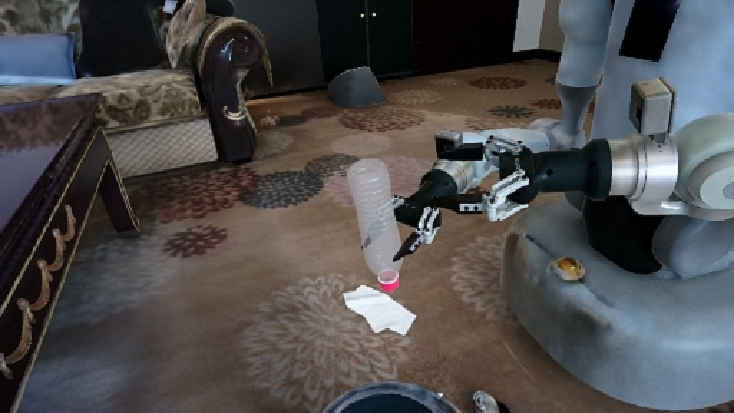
The white paper sheet located at x=366, y=301 — depth? -> about 109 centimetres
how far is it the white paper sheet located at x=366, y=301 to the translucent plastic bottle located at x=380, y=257 -> about 56 centimetres
Depth ordering question: the spot at pixel x=706, y=59 in front of the spot at pixel x=278, y=204 relative to the camera? True or false? -> true
What's the range from the camera to the translucent plastic bottle located at x=380, y=257? -> about 57 centimetres
What is the Euclidean distance between the spot at pixel x=561, y=291 and the spot at pixel x=278, y=204? -> about 116 centimetres
Taking 200 centimetres as the threshold, is the spot at pixel x=363, y=331 beyond it from the camera? True or false? -> false
